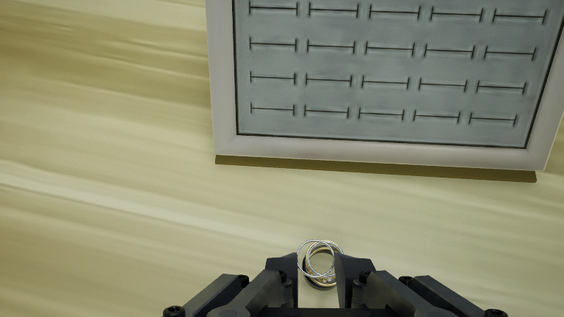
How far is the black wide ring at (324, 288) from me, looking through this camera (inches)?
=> 10.0 inches or so.
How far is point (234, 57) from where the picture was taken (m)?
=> Around 0.262 meters.
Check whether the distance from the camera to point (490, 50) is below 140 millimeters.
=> No.
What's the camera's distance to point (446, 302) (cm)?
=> About 13.1 centimeters.
